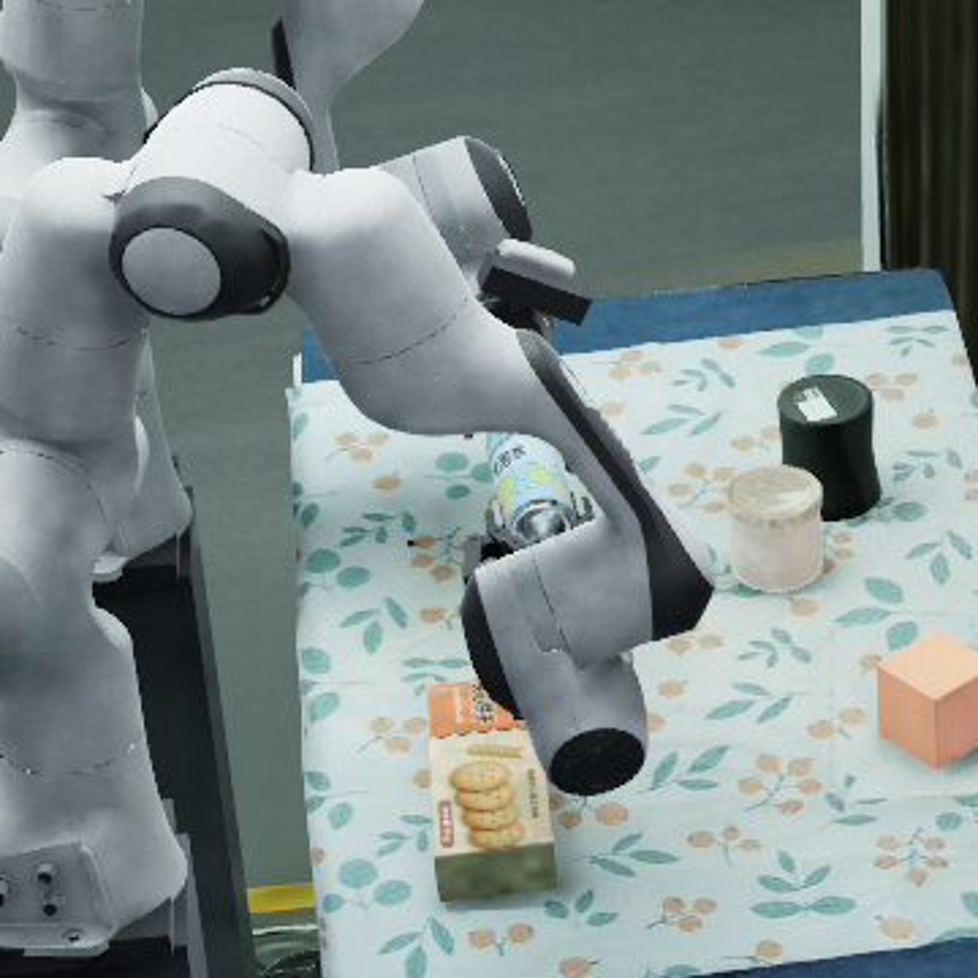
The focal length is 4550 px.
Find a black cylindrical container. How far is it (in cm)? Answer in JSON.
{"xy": [829, 411], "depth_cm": 384.0}
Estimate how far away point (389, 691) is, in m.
3.687
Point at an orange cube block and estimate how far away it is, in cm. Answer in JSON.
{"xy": [935, 691], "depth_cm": 354.7}
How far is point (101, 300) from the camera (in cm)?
311.2
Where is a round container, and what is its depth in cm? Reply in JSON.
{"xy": [778, 566], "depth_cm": 377.3}
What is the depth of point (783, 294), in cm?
419.8
